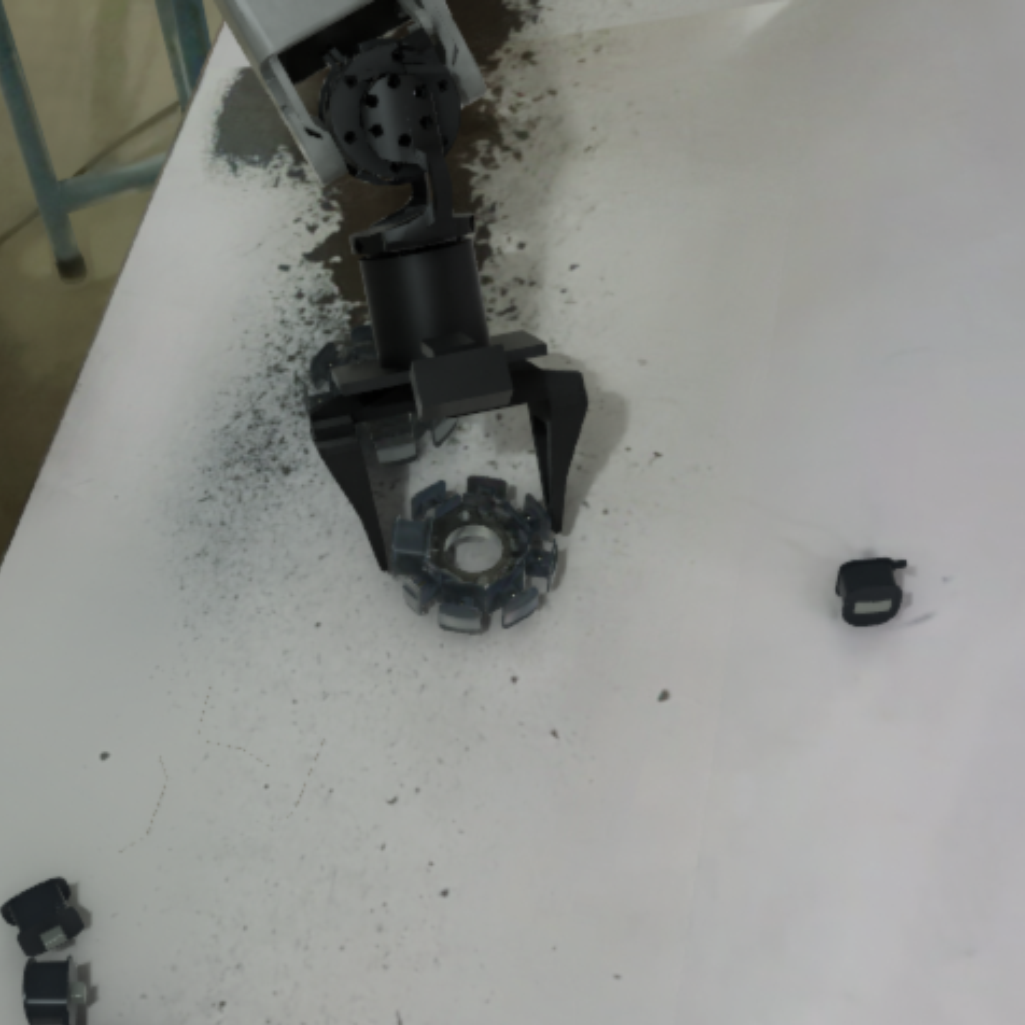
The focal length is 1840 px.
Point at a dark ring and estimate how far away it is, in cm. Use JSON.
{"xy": [487, 520], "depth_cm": 94.9}
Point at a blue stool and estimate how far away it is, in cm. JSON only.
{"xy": [63, 242], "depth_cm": 212.9}
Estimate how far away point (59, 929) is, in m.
0.830
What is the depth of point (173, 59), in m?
2.206
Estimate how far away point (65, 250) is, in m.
2.140
